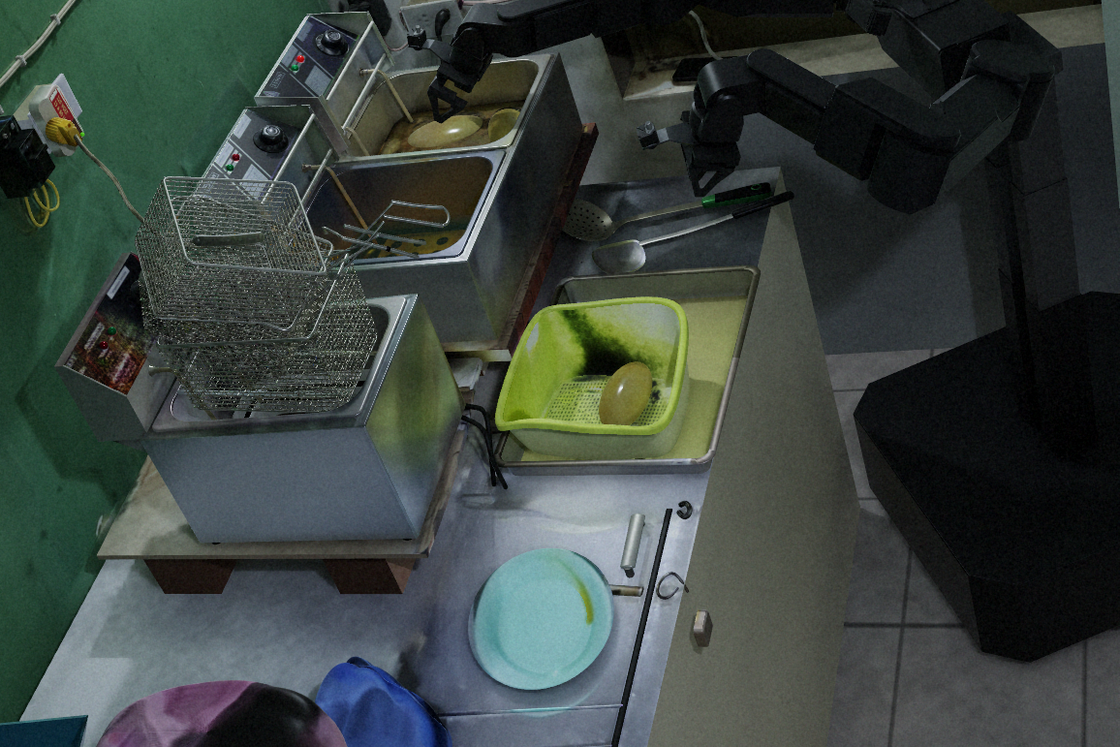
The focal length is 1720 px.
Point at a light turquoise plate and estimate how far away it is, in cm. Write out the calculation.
Location: (531, 647)
Edge pixels: (486, 673), (594, 564)
Span in pixels = sqrt((594 - 486)**2 + (673 - 564)**2) = 153 px
Real span ~ 21.8 cm
Distance from the camera = focal length * real span / span in pixels = 1720 * 21.8 / 153 = 245.1 cm
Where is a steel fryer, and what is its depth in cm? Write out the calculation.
Location: (228, 471)
Edge pixels: (178, 506), (460, 389)
Span in pixels = sqrt((460 - 178)**2 + (506 - 389)**2) = 305 px
Real span ~ 43.8 cm
Distance from the camera = focal length * real span / span in pixels = 1720 * 43.8 / 305 = 247.0 cm
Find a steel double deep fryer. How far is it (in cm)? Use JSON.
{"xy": [535, 157], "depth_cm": 281.3}
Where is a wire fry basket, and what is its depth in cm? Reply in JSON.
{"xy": [222, 240], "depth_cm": 219.8}
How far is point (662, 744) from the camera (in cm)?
219.2
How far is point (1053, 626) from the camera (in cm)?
301.5
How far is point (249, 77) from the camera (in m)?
3.250
